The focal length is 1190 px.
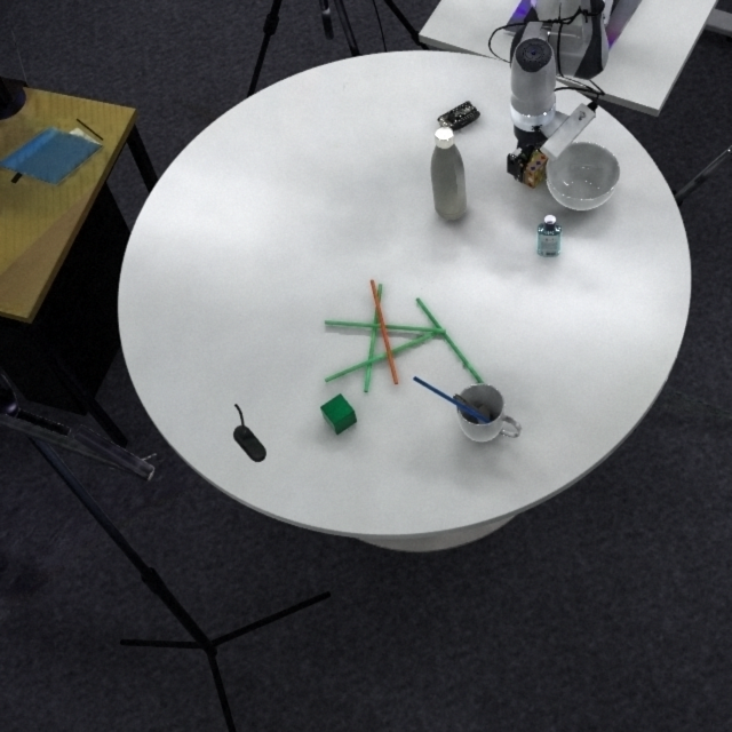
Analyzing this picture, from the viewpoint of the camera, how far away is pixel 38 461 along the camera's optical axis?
3.19 metres

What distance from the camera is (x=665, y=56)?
2685 mm

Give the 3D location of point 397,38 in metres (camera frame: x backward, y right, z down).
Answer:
(-3.785, 0.100, -1.047)

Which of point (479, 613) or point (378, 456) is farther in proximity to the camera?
point (479, 613)

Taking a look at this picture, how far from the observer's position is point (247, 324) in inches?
96.77

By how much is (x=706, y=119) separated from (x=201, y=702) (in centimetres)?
217.8

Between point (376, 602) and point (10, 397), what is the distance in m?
1.54

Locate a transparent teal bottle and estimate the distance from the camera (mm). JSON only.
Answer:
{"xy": [547, 246], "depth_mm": 2420}

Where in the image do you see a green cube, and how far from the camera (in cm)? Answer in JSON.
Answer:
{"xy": [341, 420], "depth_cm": 227.4}

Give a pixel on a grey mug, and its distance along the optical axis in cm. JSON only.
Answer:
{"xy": [496, 411], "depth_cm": 227.2}

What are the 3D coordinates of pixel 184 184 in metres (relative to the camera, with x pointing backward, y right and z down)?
(-2.653, -0.406, -0.406)

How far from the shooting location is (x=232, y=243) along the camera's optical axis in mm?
2562

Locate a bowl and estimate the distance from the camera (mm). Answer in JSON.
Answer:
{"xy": [589, 187], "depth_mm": 2522}

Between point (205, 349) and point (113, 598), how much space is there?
87.6cm

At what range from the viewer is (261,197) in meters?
2.61

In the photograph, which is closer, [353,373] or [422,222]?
[353,373]

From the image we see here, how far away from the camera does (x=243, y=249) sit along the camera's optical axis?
100.39 inches

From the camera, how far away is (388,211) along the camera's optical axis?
255.8 cm

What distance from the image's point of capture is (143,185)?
3608mm

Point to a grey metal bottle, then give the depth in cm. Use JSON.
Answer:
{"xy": [447, 166], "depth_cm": 236.8}

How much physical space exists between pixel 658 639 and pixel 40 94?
6.411 ft

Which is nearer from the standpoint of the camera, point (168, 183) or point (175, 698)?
point (168, 183)
